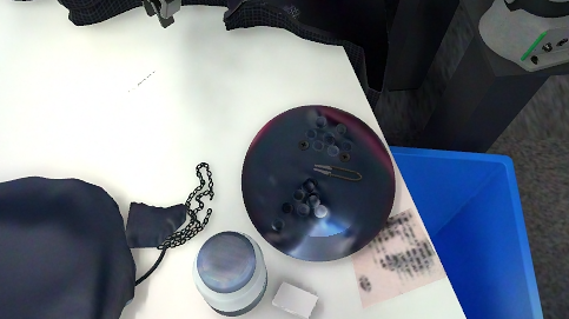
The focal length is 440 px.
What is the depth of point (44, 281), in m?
0.531
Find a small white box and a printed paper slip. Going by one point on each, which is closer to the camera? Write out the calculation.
Small white box: pixel (293, 305), depth ≈ 57.7 cm
Printed paper slip: pixel (408, 266), depth ≈ 64.0 cm
Comparison: 57.7 < 64.0
Answer: small white box
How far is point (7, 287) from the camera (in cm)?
52.6
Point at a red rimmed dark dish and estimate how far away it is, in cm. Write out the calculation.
Location: (263, 167)
Edge pixels: (241, 183), (395, 183)
Size in pixels = 395 - 241 = 154 px
Real size ≈ 23.5 cm
Distance = focal length * real size / size in pixels = 440 * 23.5 / 154 = 67.1 cm
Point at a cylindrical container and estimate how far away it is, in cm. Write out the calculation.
Location: (229, 271)
Edge pixels: (226, 231), (226, 292)
Size in pixels = 292 - 231 = 61 px
Real size ≈ 6.6 cm
Distance = focal length * real size / size in pixels = 440 * 6.6 / 61 = 47.6 cm
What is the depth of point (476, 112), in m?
1.041
